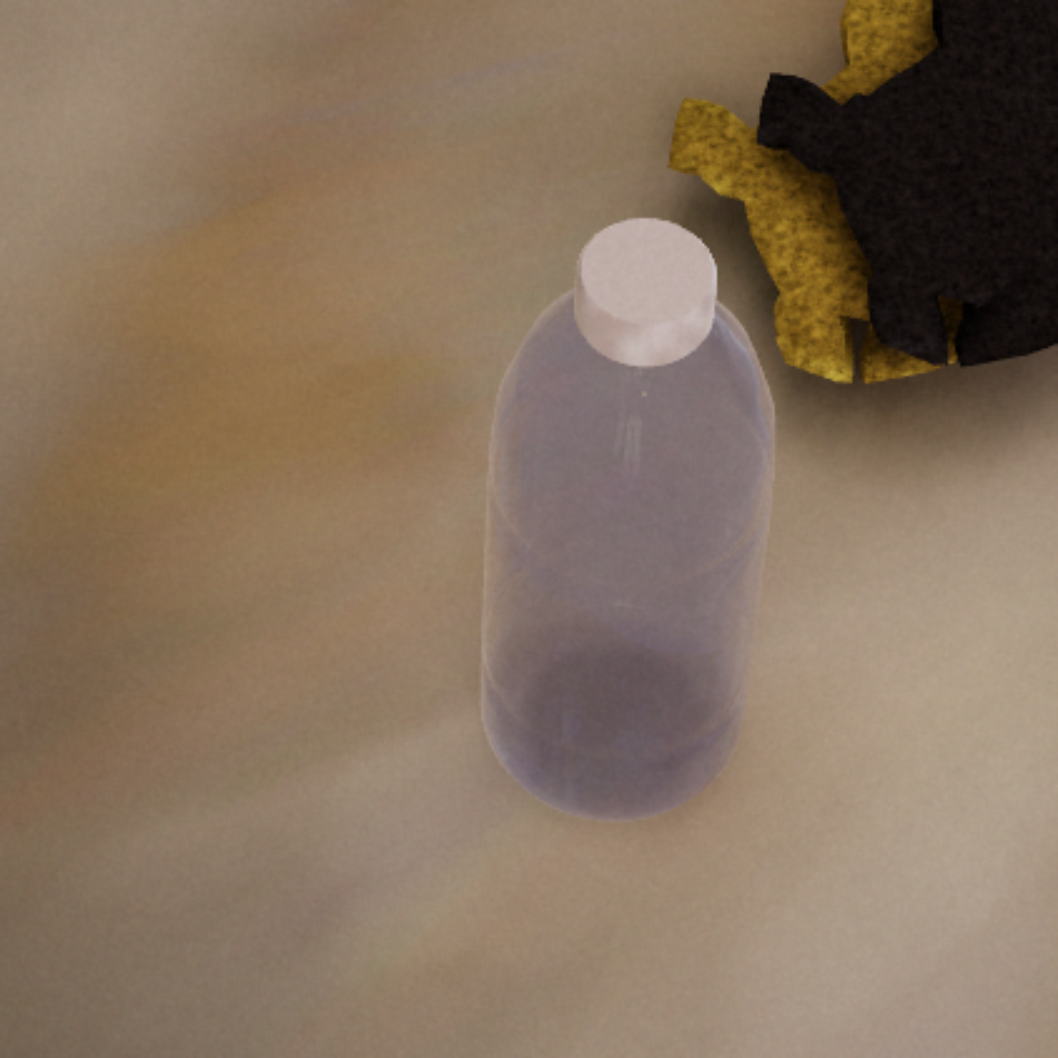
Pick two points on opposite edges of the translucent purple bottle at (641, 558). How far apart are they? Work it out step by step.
Physical size: about 6.3 cm
Edge pixels: (483, 548), (764, 567)
Size in pixels = sqrt((764 - 483)^2 + (567 - 548)^2) = 282 px
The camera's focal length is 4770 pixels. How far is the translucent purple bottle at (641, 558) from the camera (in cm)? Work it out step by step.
Depth = focal length * physical size / size in pixels = 4770 * 6.3 / 282 = 106.6 cm
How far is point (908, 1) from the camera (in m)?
1.252
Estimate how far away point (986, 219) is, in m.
1.211
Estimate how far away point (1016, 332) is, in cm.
119.7
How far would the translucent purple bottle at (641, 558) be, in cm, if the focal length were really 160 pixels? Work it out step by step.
Depth = focal length * physical size / size in pixels = 160 * 6.3 / 282 = 3.6 cm
